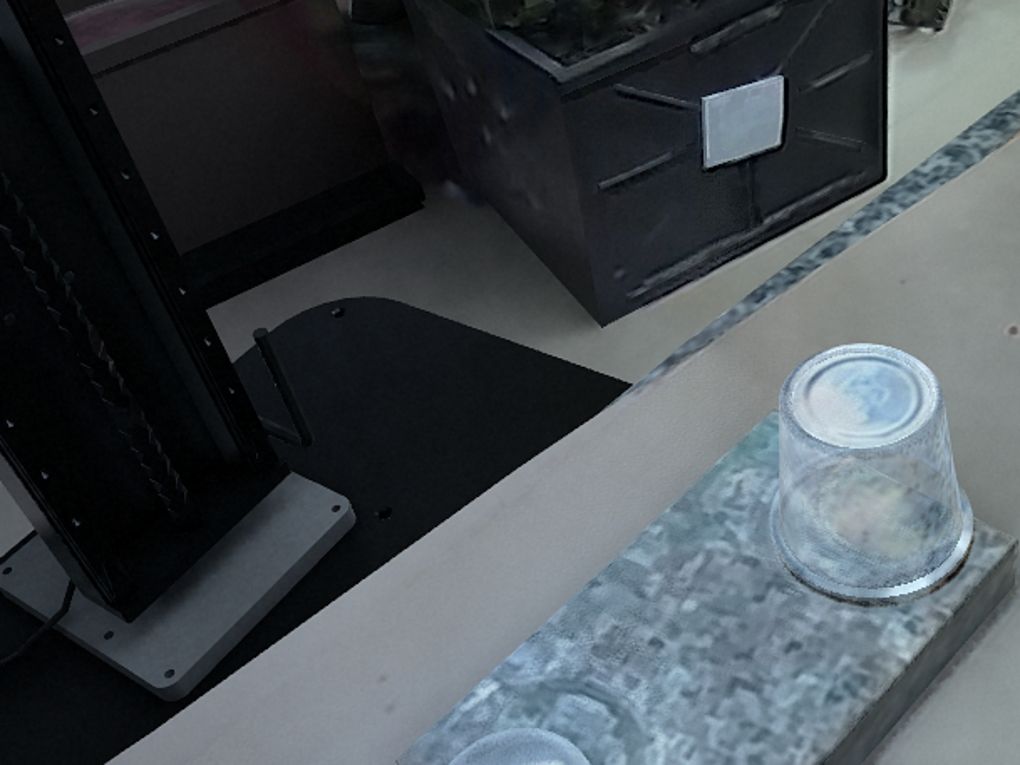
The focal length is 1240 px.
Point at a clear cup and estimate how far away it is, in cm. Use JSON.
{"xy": [866, 491], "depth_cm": 21.2}
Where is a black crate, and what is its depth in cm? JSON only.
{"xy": [633, 191], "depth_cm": 138.7}
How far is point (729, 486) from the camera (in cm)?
25.4
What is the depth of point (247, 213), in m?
1.674
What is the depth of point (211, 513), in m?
0.799
